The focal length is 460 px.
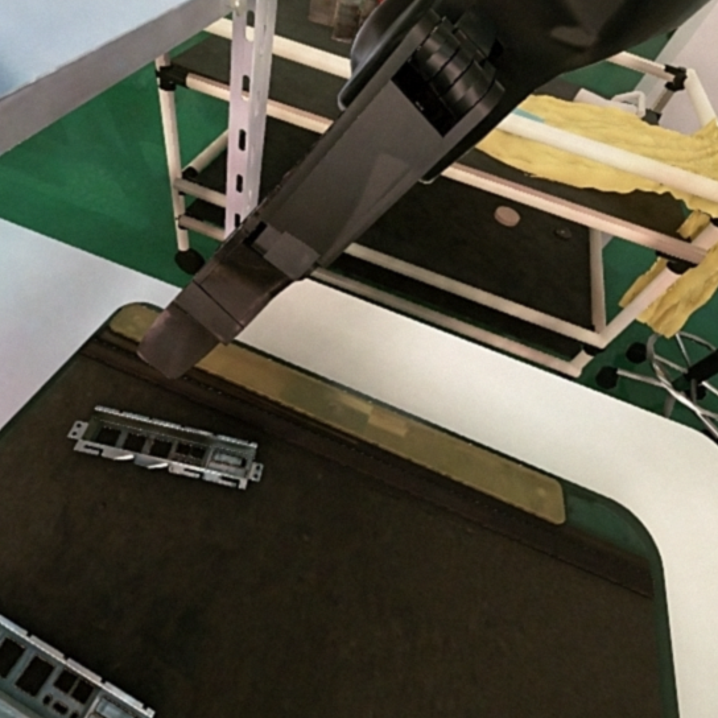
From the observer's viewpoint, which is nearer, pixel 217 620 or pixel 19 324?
pixel 217 620

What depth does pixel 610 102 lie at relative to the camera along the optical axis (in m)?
1.074

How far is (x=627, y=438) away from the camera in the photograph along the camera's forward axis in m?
0.540

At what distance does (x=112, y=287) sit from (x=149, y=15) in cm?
41.6

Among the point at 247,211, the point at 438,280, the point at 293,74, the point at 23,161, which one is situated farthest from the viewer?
the point at 23,161

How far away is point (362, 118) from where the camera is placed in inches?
3.29

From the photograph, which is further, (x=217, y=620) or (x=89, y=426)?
(x=89, y=426)

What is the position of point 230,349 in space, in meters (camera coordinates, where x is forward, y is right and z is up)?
(0.415, -0.119, 0.011)

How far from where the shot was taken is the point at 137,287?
1.887 ft

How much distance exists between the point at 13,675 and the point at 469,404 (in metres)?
0.416

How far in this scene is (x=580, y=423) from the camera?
53.5 centimetres

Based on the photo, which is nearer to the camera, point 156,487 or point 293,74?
point 156,487

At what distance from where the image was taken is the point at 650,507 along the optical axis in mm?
500

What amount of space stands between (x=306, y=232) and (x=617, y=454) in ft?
1.715

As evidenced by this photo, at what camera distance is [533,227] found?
1.324 m

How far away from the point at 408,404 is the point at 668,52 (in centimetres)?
162.9

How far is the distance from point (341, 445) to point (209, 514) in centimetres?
11.5

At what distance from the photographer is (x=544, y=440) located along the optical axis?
51.0 cm

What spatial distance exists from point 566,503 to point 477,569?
0.358 feet

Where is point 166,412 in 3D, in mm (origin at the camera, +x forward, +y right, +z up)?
(374, -159, -42)

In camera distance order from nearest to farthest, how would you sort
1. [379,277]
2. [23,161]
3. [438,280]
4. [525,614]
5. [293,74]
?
[525,614] < [293,74] < [438,280] < [379,277] < [23,161]

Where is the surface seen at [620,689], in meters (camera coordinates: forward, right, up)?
(0.360, 0.177, -0.223)

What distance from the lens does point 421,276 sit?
3.422 ft
